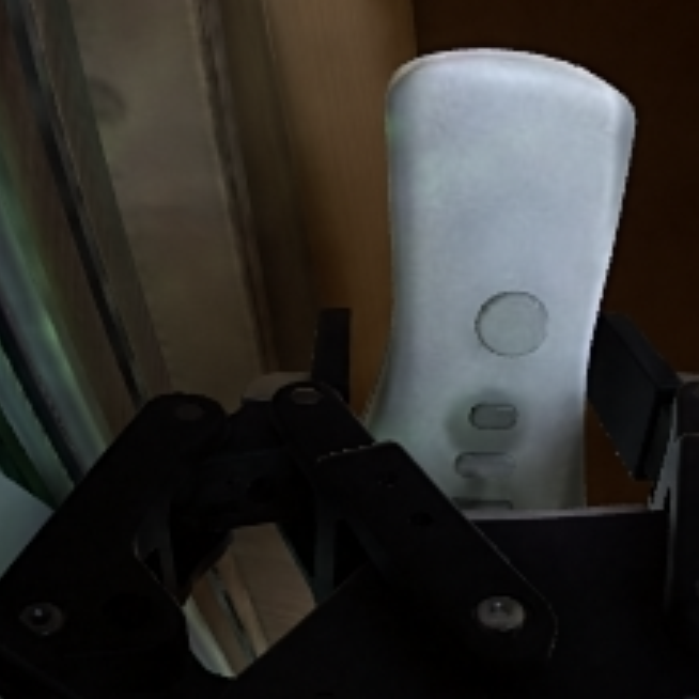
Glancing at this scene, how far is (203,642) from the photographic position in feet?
0.985

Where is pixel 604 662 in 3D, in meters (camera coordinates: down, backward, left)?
(0.035, -0.075, -0.027)

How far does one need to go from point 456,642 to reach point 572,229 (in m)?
0.084

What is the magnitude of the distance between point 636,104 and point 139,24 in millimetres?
250

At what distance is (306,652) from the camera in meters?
0.077

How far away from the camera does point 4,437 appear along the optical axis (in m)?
0.265

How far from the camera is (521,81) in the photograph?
119 millimetres

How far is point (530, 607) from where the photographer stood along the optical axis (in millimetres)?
75

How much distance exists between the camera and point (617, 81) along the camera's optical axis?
0.308 meters

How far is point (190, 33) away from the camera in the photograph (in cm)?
14.4

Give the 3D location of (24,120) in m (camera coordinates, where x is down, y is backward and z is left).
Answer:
(-0.045, -0.137, 0.067)

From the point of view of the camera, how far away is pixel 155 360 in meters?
0.216

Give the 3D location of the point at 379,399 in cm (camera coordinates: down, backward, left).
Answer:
(1.1, -15.8, -0.6)

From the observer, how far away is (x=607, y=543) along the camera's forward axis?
93 mm
